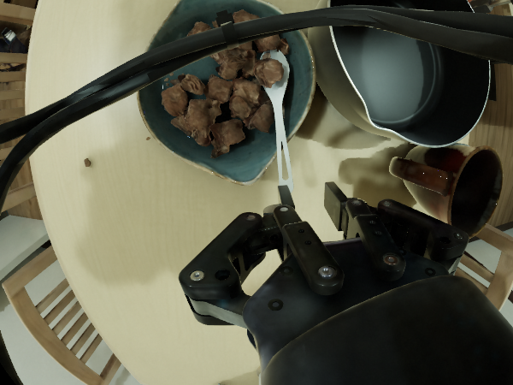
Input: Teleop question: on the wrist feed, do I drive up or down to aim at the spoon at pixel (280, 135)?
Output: Up, as the camera sees it.
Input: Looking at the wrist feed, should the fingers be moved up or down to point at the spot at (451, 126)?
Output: Up, in its own frame.
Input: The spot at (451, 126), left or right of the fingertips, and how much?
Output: It's 17.9 cm to the right.
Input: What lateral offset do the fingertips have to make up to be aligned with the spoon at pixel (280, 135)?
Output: Looks like 1.4 cm to the left.
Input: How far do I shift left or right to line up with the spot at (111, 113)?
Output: Roughly 22.4 cm to the left.
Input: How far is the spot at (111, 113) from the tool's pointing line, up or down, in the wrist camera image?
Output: Jog 7.1 cm up.
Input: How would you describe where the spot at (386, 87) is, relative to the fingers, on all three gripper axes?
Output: Estimate: 11.9 cm to the right, 9.4 cm up and 9.7 cm forward.
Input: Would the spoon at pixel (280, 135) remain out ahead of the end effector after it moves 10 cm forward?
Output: no
